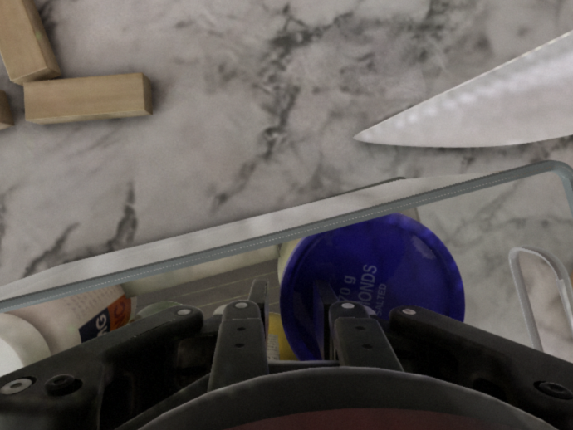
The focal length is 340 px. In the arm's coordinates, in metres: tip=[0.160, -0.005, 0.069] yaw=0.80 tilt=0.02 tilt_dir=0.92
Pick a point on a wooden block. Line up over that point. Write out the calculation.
Wooden block: at (10, 7)
Spot straight below the gripper: (288, 296)
Error right in the picture ≈ -0.174 m
Error up in the picture ≈ 0.167 m
Picture right, in the arm's axes = (cos(yaw), sin(yaw)) = (cos(0.80), sin(0.80)) = (0.697, 0.717)
Picture up, in the arm's axes = (-sin(yaw), cos(yaw)) = (-0.717, 0.697)
Move = error right × picture right + error up × picture up = -0.174 × (0.697, 0.717) + 0.167 × (-0.717, 0.697) = (-0.241, -0.008) m
Target = tip + move = (0.160, -0.005) + (-0.241, -0.008) = (-0.081, -0.013) m
Length of the move = √((-0.241)² + (-0.008)²) = 0.241 m
Lined up before moving (within 0.02 m)? 0.241 ≥ 0.02, so no
